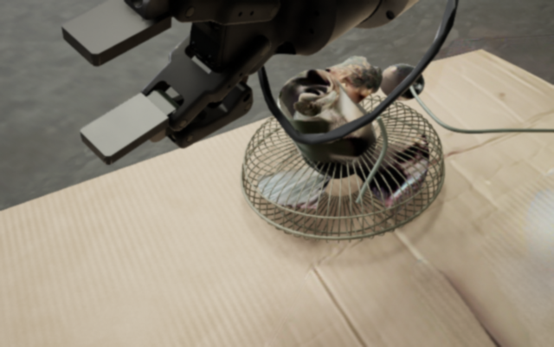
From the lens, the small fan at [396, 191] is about 61.4cm away.
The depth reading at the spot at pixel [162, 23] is 22.3cm.
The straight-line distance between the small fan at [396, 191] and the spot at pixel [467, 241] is 9.0cm.
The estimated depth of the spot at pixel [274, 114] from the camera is 30.1cm.
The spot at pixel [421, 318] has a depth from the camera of 53.0cm.
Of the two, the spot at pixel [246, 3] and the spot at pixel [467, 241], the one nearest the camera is the spot at pixel [246, 3].
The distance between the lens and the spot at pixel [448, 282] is 55.7cm.
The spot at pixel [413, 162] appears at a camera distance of 63.4cm.
